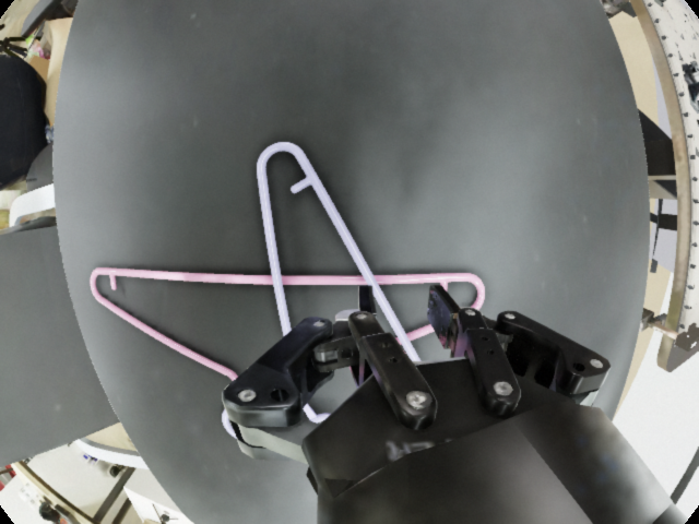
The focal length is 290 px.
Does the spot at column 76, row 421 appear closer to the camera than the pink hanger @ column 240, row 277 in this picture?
No
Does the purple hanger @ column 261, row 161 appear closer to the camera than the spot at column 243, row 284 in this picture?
Yes
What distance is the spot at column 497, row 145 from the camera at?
21.1 cm
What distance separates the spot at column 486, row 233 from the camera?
22.4 cm
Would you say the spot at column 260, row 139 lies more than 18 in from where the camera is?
No
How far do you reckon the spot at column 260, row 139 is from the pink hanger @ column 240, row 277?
11.1 cm
